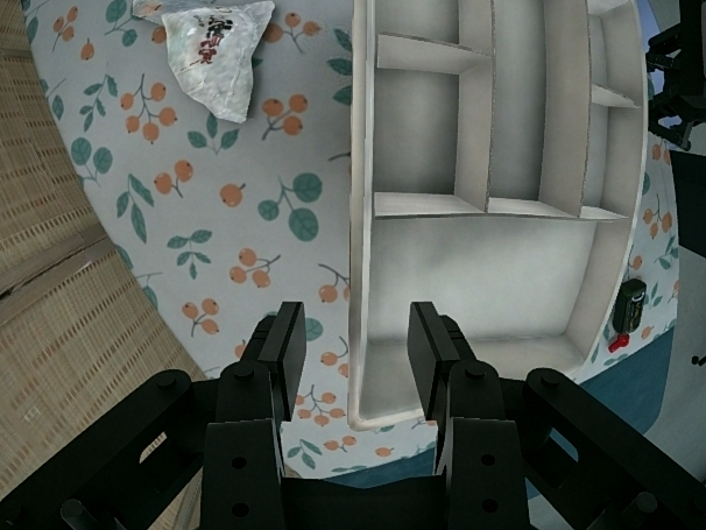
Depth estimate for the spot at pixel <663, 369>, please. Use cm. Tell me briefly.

About 45.2cm.

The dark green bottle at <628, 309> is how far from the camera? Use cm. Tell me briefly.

Depth: 36.1cm.

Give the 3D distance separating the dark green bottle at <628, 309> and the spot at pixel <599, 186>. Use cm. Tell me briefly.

approx 34.0cm

